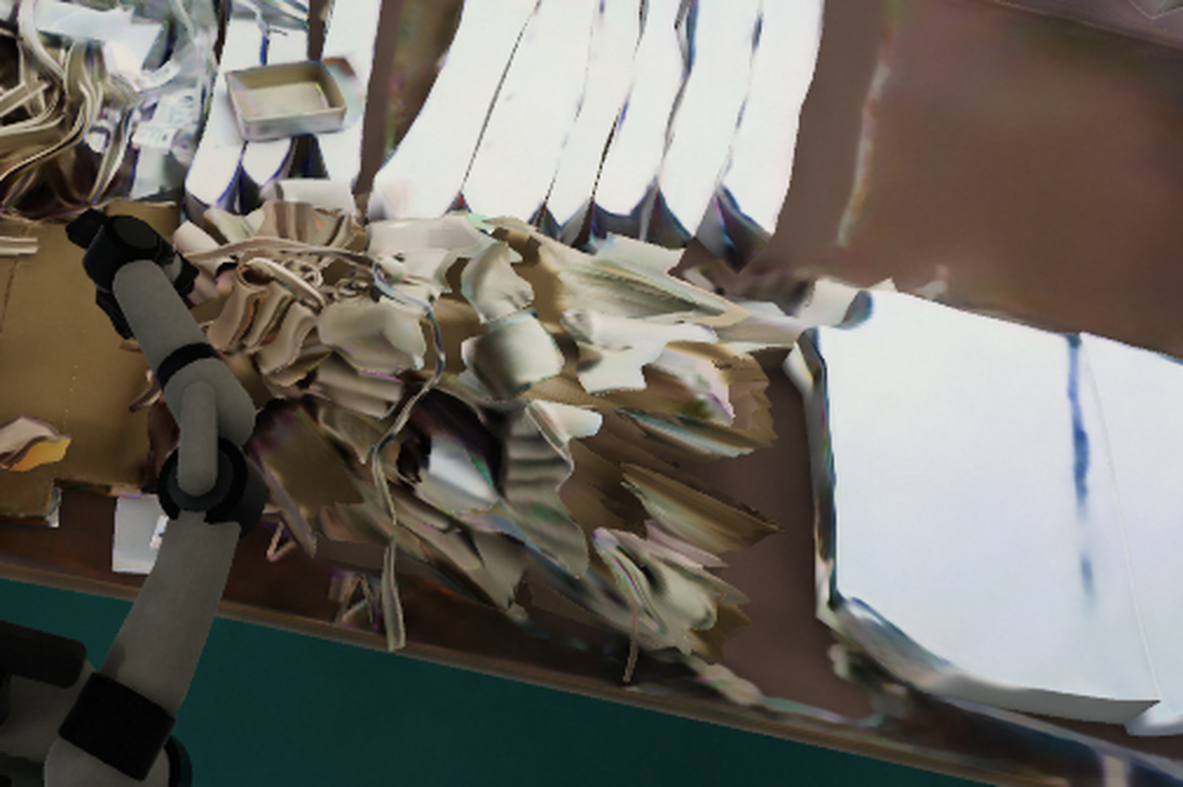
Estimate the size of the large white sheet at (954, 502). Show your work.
Physical size: about 53.9 cm
Edge pixels: (909, 295), (999, 707)
Apparent size = sqrt((999 - 909)^2 + (707 - 295)^2) = 422 px
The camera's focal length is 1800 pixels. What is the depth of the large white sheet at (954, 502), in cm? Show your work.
Depth = focal length * physical size / apparent size = 1800 * 53.9 / 422 = 229.9 cm
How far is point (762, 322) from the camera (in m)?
2.435
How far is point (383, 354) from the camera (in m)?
2.014
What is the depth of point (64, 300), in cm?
226.9
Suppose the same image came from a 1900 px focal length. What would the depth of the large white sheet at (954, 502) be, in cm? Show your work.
Depth = focal length * physical size / apparent size = 1900 * 53.9 / 422 = 242.7 cm
